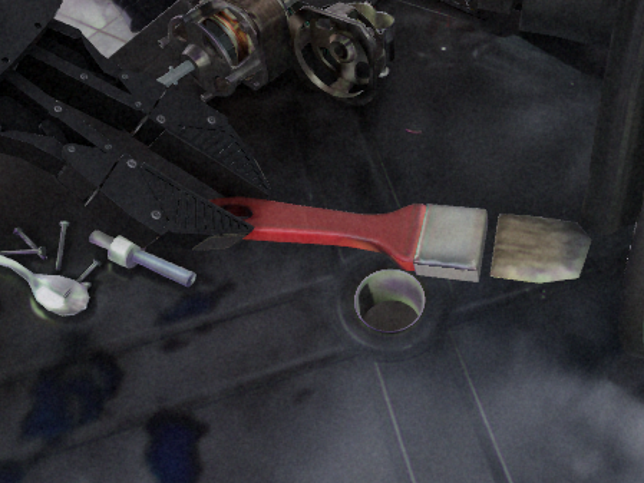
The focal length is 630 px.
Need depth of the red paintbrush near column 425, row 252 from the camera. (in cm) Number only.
32.1

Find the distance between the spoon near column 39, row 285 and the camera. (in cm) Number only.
46.7

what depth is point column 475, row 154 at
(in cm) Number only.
49.3

